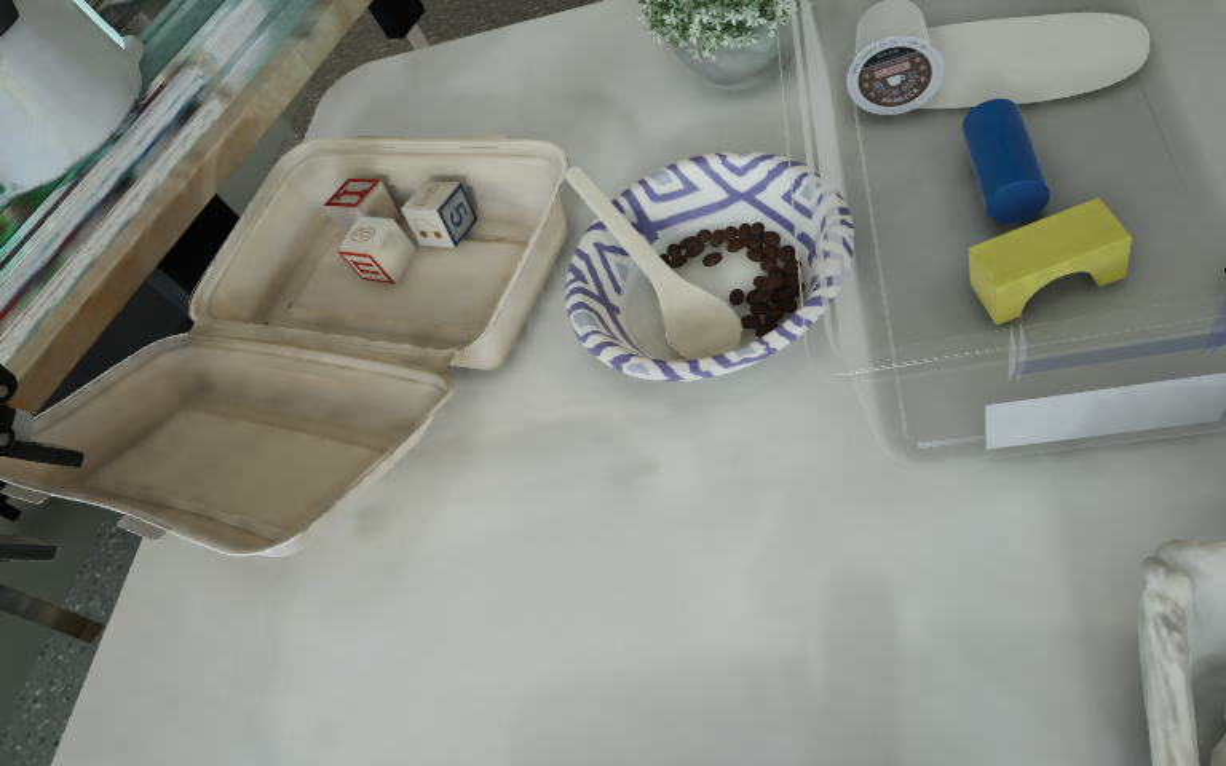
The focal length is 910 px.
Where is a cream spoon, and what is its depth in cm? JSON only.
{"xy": [719, 332], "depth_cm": 47.5}
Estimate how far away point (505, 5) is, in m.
2.15
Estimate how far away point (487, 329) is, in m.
0.48
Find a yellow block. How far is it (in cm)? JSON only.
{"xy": [1057, 240], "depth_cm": 40.4}
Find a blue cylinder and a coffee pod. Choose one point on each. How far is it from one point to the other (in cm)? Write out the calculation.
Blue cylinder: at (1014, 173), depth ≈ 43.1 cm
Coffee pod: at (909, 67), depth ≈ 48.9 cm
Difference across the image ≈ 7.7 cm
Depth difference = 48.9 - 43.1 = 5.8 cm
Straight-line distance = √(difference across the image² + depth difference²) = √(7.7² + 5.8²) = 9.6 cm
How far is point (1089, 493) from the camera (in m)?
0.37
